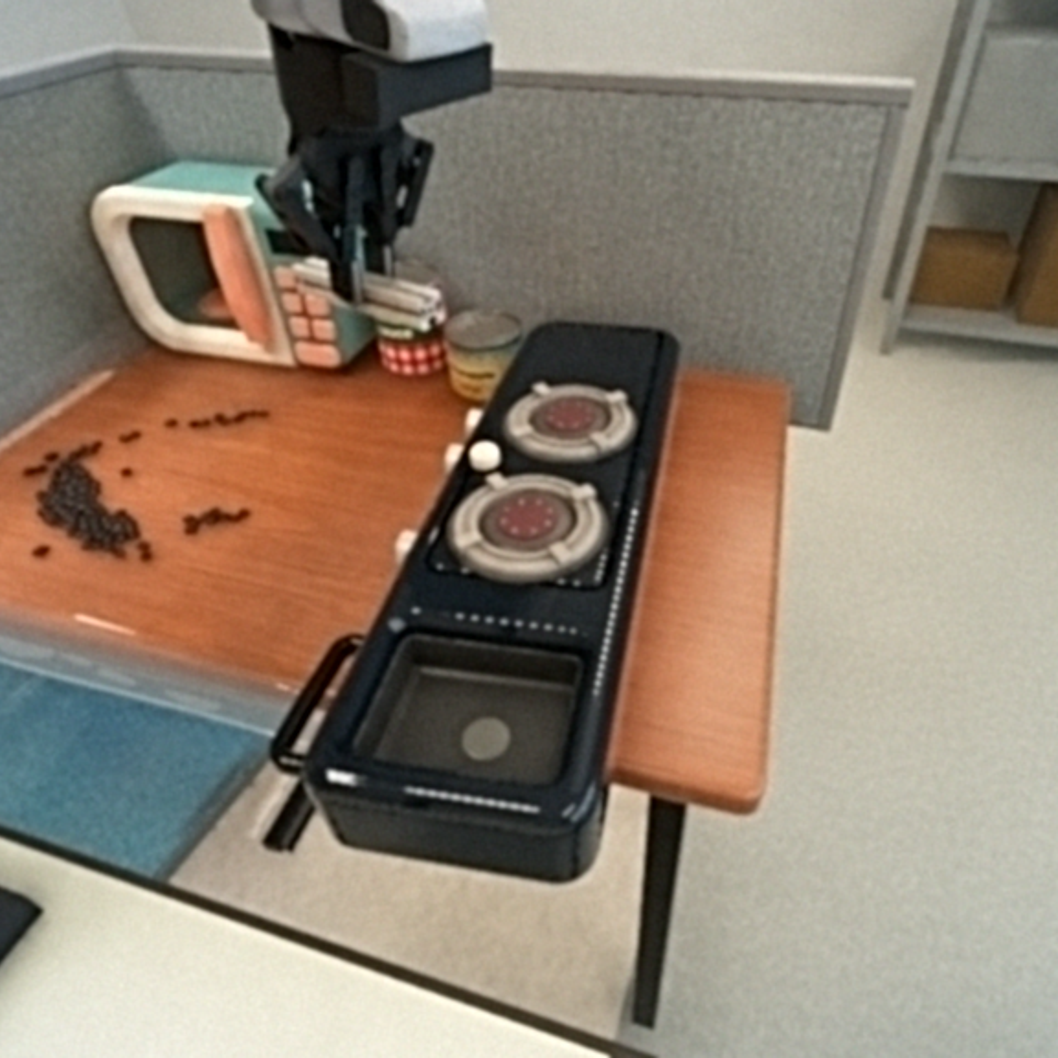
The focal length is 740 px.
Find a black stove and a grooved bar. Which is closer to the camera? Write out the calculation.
Black stove: at (568, 513), depth ~ 44.2 cm
Grooved bar: at (397, 307), depth ~ 51.9 cm
Depths: 44.2 < 51.9
Closer to the camera: black stove
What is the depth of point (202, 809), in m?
1.09
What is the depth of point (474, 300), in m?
0.71
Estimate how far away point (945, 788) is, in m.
1.15
